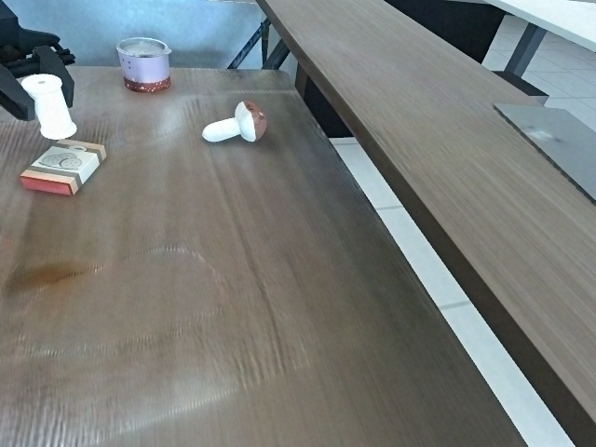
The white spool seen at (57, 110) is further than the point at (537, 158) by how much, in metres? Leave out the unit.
0.068

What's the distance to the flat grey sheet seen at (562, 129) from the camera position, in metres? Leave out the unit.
0.303

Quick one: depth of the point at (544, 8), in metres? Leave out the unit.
1.477

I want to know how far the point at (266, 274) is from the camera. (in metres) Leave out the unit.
0.332

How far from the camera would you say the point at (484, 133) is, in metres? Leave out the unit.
0.283

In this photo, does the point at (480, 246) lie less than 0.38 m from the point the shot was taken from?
Yes

